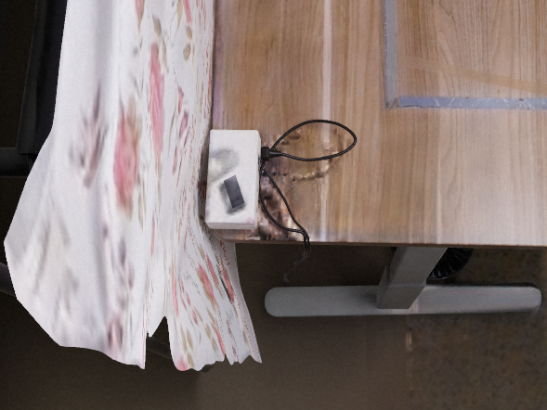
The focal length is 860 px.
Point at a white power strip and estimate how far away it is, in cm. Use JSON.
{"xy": [237, 193], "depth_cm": 122.1}
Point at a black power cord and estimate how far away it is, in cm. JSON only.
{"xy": [271, 154], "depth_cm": 124.4}
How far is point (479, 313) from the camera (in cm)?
207.0
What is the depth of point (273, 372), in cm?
207.3
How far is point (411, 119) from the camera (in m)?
1.289
